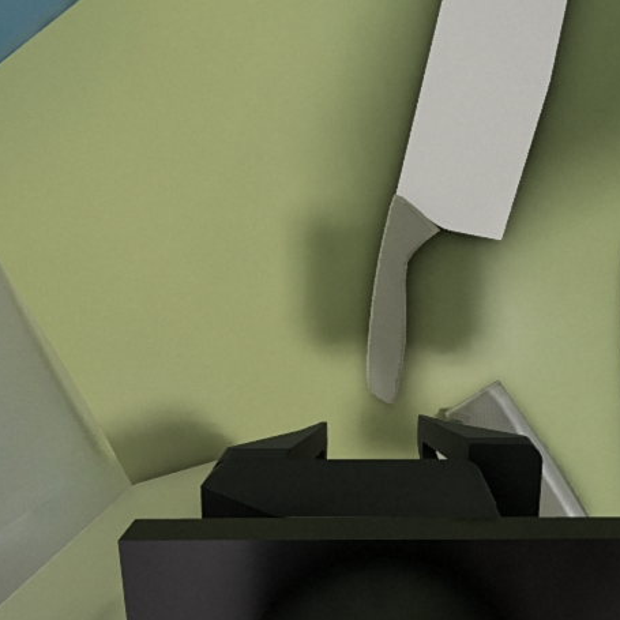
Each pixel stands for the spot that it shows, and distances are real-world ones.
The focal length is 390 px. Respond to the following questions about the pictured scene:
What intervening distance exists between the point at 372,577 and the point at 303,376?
21.0 centimetres

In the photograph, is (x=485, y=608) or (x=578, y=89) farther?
(x=578, y=89)

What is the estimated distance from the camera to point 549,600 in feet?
0.238

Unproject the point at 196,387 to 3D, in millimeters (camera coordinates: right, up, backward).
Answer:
(-80, -58, -314)

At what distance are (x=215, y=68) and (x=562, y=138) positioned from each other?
213mm

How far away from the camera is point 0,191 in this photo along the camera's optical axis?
1.073ft

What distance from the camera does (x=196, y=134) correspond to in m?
0.263

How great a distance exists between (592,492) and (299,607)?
25.6 centimetres

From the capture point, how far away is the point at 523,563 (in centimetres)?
7.2

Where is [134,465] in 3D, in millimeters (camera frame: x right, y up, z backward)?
(-138, -128, -355)

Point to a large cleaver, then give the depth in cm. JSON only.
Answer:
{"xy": [492, 85], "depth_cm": 18.8}

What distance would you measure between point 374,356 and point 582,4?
0.223 meters

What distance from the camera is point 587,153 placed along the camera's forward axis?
189mm

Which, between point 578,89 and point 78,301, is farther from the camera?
point 78,301

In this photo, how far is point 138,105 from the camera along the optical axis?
0.272 meters

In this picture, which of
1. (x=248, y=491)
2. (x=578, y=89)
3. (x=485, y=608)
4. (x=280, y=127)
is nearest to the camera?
(x=485, y=608)

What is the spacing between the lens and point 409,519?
0.079m

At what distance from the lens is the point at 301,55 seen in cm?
22.8
